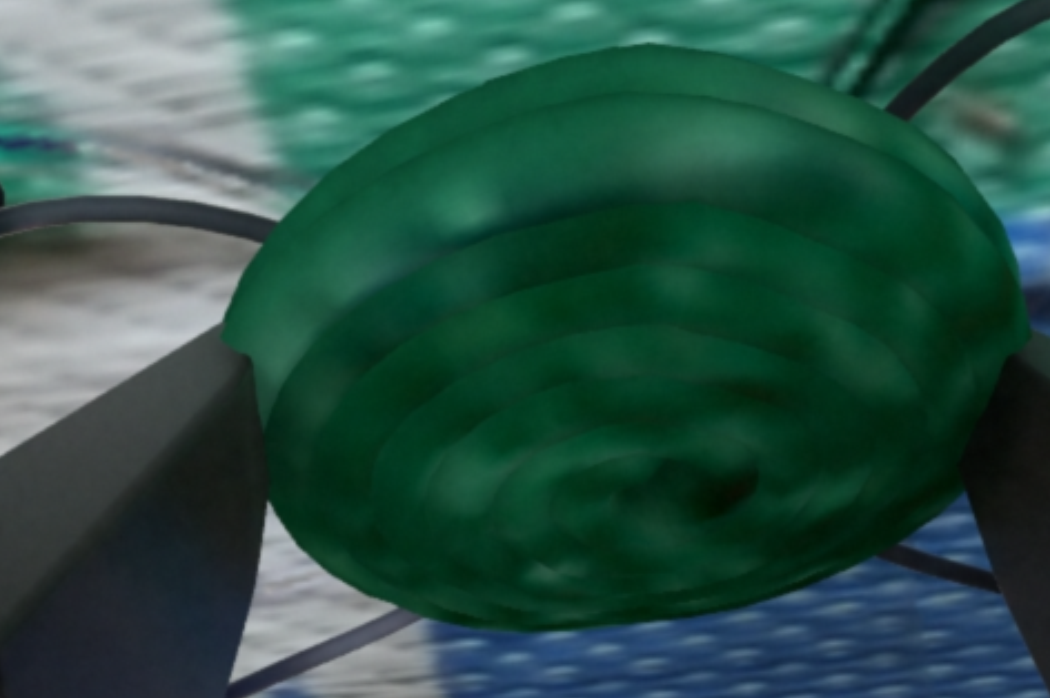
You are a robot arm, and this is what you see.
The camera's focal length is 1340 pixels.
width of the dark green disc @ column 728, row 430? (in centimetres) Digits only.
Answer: 5.7
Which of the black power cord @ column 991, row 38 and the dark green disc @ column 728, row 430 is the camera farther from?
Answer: black power cord
